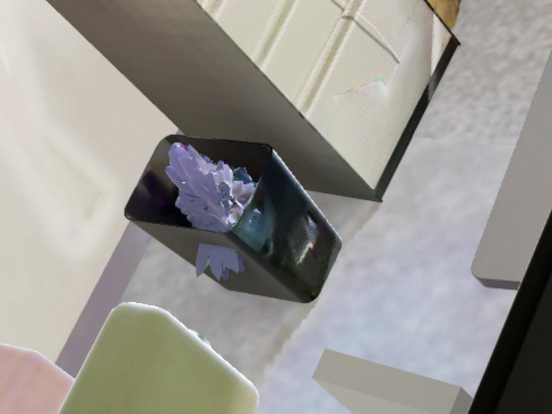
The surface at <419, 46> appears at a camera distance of 11.3 feet.
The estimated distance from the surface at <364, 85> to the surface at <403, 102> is 0.4 feet.
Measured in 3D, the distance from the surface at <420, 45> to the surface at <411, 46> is 0.1 feet.
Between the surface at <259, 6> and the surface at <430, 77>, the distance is 1.7 feet.
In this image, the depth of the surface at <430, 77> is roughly 11.4 feet.
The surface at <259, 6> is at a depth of 10.2 feet.
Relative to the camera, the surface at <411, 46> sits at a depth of 11.3 feet.
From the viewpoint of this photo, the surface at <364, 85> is 11.0 feet away.
